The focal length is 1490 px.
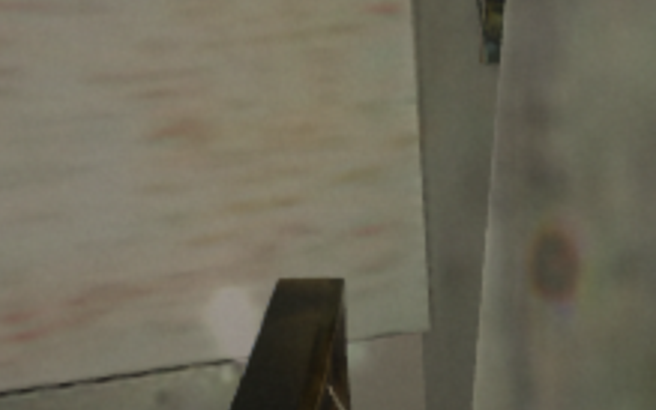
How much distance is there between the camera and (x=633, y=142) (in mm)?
174

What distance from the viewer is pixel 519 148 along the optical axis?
0.624ft

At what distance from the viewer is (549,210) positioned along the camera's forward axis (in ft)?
0.605

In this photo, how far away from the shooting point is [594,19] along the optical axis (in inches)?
6.98

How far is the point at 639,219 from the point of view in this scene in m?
0.174

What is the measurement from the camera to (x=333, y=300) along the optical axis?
147mm

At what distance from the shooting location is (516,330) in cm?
19.1

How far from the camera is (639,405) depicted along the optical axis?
0.176 metres
